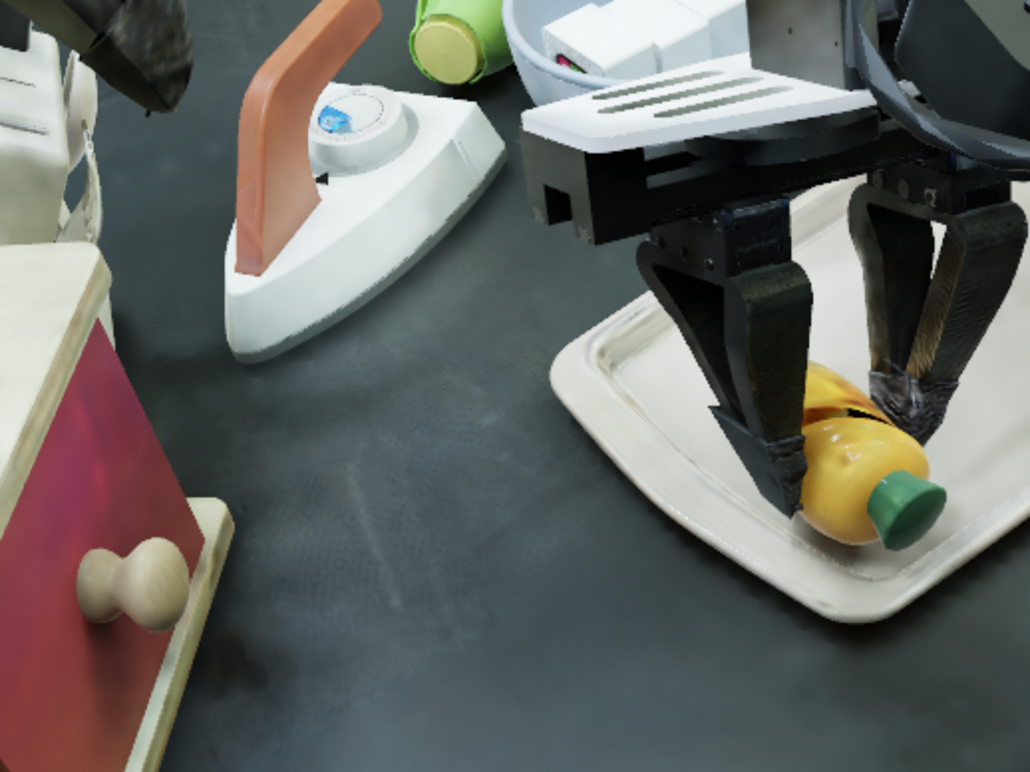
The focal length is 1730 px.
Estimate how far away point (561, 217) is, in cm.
41.3
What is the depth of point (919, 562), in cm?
46.7
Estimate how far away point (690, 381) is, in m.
0.539
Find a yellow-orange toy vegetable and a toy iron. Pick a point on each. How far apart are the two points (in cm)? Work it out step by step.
Yellow-orange toy vegetable: pixel (873, 460), depth ≈ 45.1 cm
Toy iron: pixel (331, 245), depth ≈ 57.3 cm
Offset in the image plane ≈ 18.2 cm
Depth offset = 57.3 - 45.1 = 12.2 cm
Straight-line distance = √(offset in the image plane² + depth offset²) = √(18.2² + 12.2²) = 21.9 cm
